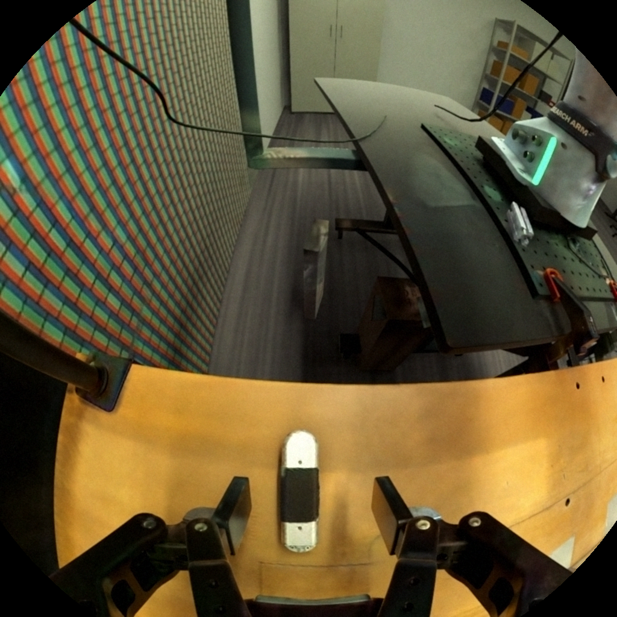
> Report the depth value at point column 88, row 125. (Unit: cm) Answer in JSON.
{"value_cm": 24.1}
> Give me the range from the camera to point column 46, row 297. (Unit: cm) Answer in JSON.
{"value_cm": 23.5}
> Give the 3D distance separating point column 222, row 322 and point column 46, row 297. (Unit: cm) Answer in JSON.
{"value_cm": 81.9}
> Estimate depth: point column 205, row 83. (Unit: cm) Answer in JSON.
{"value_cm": 60.3}
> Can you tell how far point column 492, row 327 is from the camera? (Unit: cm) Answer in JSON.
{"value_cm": 19.3}
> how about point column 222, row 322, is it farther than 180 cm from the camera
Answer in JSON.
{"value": false}
